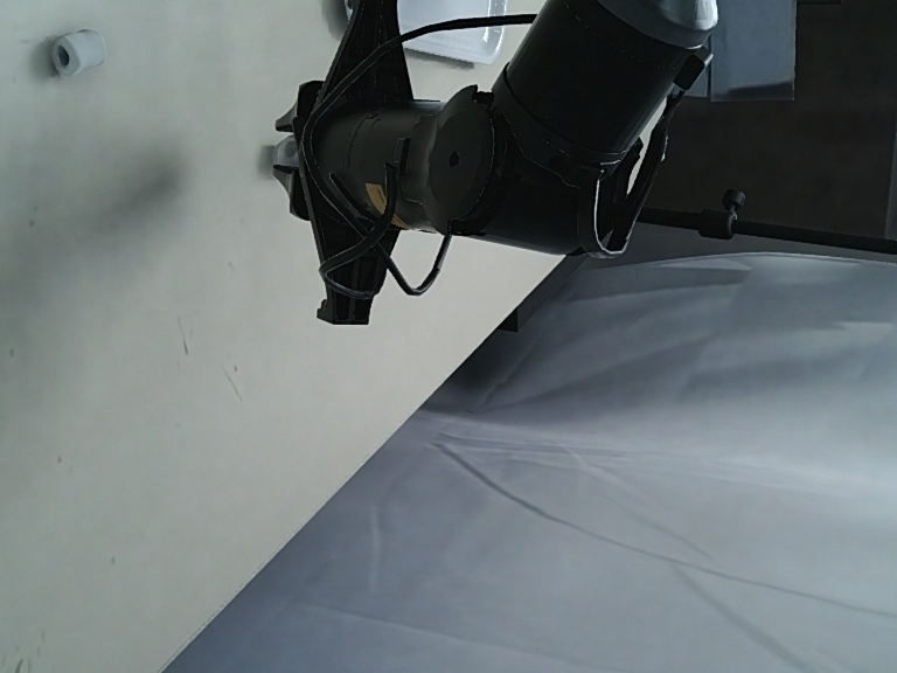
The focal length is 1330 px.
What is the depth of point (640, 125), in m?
0.493
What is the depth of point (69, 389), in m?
0.657
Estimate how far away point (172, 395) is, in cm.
73.7
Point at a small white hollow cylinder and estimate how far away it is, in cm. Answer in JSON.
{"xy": [67, 56], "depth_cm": 61.1}
